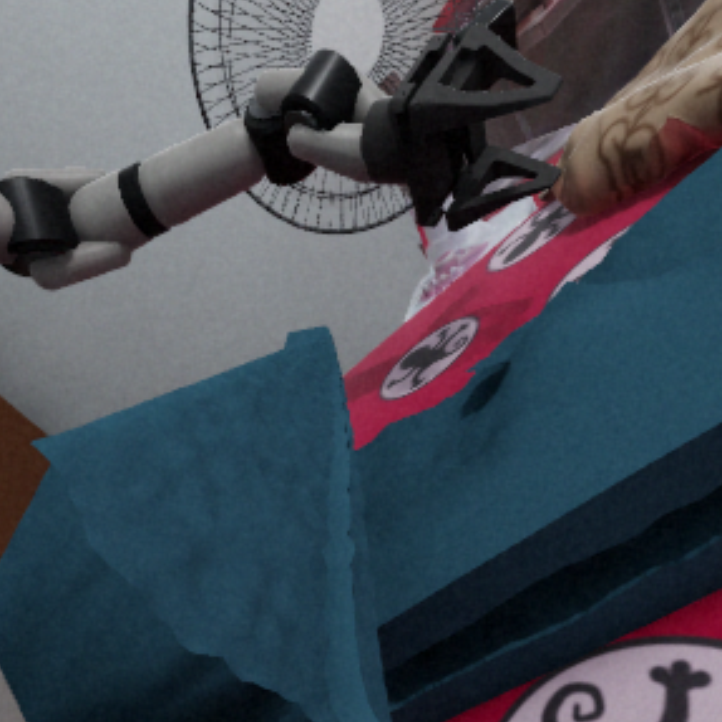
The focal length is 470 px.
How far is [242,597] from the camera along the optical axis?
0.052 meters

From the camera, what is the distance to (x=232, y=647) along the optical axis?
0.142 feet

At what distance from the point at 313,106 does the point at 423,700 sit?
45.1cm

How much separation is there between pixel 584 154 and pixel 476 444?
369mm

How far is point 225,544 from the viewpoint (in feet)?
0.195

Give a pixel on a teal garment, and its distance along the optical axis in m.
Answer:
(698, 373), 0.167 m

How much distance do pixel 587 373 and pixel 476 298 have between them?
38.5 centimetres

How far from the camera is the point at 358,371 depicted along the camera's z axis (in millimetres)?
678

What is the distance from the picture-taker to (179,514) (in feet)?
0.190

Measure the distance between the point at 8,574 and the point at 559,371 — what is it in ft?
0.695

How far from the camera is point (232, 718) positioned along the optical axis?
0.140 ft

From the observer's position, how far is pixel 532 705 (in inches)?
5.93

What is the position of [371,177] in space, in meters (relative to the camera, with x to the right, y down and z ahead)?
(-0.001, -0.129, 0.492)

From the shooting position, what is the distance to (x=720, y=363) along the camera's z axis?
0.542 feet

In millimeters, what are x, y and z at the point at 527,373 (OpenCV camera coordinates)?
(71, 15, 235)
